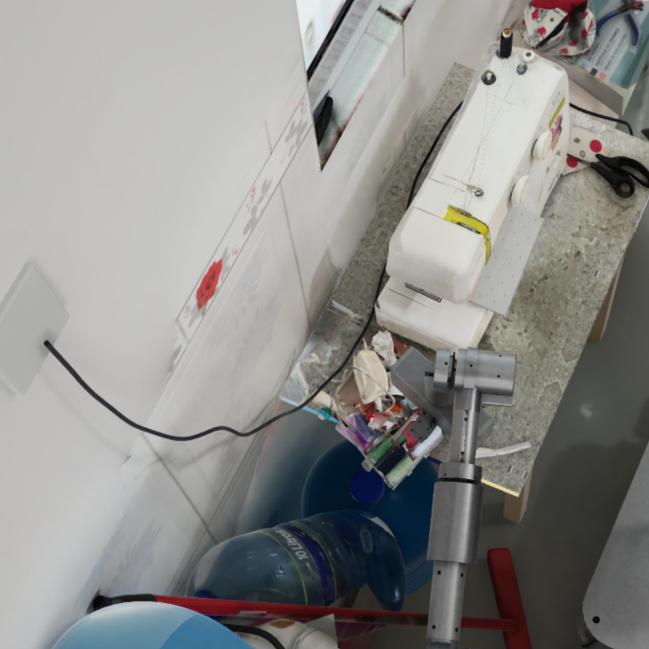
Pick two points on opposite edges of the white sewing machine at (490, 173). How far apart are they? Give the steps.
Real span ≈ 44.6 cm
Edge pixels: (411, 339), (546, 59)
Span in the image = sqrt((546 - 411)^2 + (339 - 59)^2) = 311 px
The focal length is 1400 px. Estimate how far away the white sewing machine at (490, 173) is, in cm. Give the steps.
Distance = focal length * real span / span in the image = 1400 * 44.6 / 311 = 200.8 cm
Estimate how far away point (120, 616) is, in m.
1.524
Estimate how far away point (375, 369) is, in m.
2.001
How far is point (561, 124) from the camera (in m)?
2.032
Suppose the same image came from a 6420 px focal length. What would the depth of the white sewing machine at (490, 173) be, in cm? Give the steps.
Distance = focal length * real span / span in the image = 6420 * 44.6 / 311 = 920.7 cm
